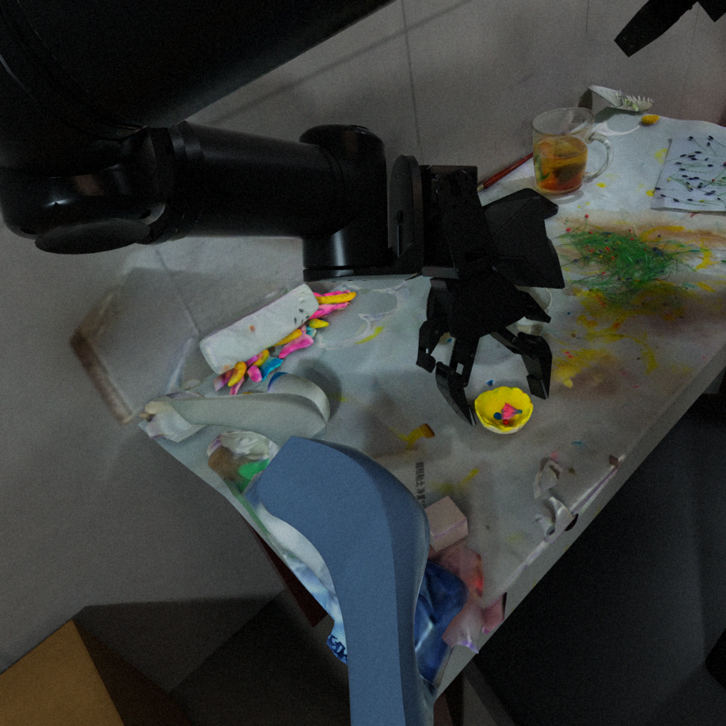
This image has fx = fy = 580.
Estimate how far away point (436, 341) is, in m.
0.54
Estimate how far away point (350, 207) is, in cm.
46.6
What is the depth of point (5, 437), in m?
0.60
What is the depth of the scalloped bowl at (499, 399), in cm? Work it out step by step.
Physical size ≈ 5.7 cm
Edges: (478, 418), (531, 401)
Size in the image = √((531 − 478)² + (418 − 401)²) = 56 px
Depth = focal length × physical size ÷ size in the image = 580 × 5.7 ÷ 56 = 59.0 cm
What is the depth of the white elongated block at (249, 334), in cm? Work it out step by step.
Physical size ≈ 15.8 cm
Edges: (205, 359), (316, 299)
Size in the image = √((316 − 205)² + (359 − 299)²) = 126 px
Depth = focal length × physical size ÷ size in the image = 580 × 15.8 ÷ 126 = 72.7 cm
